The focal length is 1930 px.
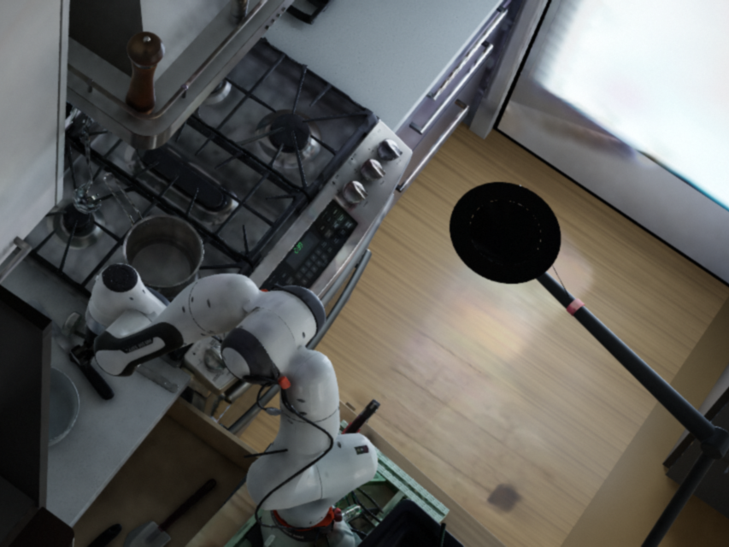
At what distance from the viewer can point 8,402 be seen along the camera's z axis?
264.1 centimetres

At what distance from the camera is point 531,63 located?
5231 millimetres

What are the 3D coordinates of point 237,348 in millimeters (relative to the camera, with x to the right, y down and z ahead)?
(-227, 133, 3435)

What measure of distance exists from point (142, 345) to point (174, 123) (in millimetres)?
450

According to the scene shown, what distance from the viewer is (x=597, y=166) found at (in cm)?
540.5

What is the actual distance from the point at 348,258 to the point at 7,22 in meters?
1.530

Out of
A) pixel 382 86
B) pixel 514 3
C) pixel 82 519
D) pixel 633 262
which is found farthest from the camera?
pixel 633 262

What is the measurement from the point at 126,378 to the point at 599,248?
1.821 meters

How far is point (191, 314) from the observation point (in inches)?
140.60

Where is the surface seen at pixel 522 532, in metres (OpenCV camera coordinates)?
(0.414, 0.678, 5.065)

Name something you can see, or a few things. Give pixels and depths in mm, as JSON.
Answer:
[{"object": "scraper", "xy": [141, 538], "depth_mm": 4153}, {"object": "silver saucepan", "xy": [167, 267], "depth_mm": 4186}]

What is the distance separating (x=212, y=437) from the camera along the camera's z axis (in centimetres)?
423.0

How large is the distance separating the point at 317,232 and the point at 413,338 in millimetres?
1004

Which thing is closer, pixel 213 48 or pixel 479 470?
pixel 213 48

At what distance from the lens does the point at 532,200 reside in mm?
2564

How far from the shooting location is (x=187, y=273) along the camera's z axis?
4.186m

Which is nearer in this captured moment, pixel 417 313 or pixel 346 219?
pixel 346 219

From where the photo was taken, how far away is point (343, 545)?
3909mm
